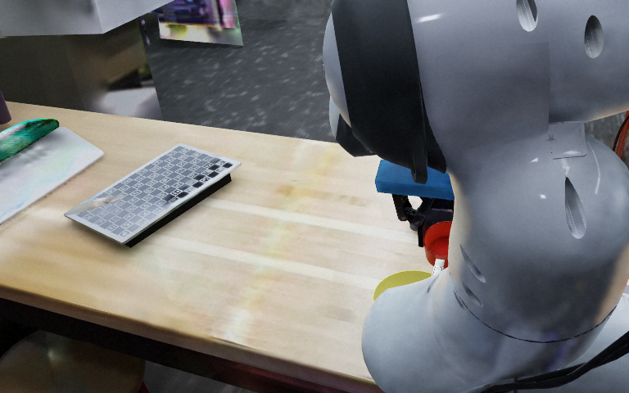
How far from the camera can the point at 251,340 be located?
3.575ft

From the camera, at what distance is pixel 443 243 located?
1042 millimetres

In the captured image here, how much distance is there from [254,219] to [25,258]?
0.427 meters

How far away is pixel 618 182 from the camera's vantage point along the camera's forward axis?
1.208 ft

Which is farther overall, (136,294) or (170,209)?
(170,209)

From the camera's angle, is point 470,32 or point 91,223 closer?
point 470,32

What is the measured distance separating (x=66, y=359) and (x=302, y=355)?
2.322 ft

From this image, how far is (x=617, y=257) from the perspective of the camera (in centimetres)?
36.8

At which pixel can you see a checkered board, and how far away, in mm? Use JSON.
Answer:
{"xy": [134, 203], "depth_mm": 1387}

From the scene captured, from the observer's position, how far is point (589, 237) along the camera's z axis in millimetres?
358

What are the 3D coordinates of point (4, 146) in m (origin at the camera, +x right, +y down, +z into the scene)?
(-0.706, -0.113, 1.634)

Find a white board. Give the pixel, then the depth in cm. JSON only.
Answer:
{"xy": [21, 173], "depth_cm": 157.4}

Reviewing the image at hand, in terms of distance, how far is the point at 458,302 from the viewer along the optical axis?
47.0 cm

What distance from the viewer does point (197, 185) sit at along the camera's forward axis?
4.599 feet

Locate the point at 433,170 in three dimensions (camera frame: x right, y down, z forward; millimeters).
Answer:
(142, -31, 855)

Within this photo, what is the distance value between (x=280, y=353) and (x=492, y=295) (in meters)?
0.693

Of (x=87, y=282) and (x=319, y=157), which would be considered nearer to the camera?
(x=87, y=282)

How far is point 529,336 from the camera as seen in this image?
0.429 metres

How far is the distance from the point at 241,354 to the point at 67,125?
3.072ft
